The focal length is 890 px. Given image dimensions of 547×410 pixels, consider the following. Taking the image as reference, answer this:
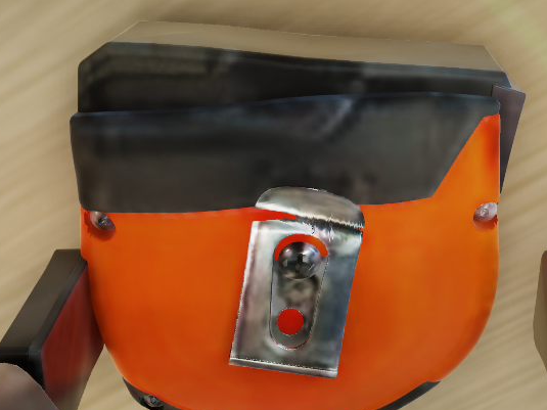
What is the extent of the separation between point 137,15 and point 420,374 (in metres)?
0.092

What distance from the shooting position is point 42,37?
188 millimetres

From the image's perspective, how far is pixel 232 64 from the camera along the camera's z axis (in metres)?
0.151

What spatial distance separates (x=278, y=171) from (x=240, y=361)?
0.117 ft

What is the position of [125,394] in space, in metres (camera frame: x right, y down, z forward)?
(-0.036, 0.046, 0.220)

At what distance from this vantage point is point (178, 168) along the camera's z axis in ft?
0.501

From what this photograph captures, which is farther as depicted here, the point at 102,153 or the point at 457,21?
the point at 457,21

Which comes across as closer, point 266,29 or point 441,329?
point 441,329

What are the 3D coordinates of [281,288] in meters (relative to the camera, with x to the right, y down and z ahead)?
(0.001, 0.015, 0.161)

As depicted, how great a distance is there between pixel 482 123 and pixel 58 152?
9.5cm

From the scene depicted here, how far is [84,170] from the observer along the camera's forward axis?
0.155 meters

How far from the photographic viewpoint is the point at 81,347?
160mm

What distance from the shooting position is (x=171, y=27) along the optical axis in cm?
17.1

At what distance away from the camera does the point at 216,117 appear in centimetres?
15.0

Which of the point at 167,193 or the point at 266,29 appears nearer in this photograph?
the point at 167,193

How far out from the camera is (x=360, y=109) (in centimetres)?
14.9
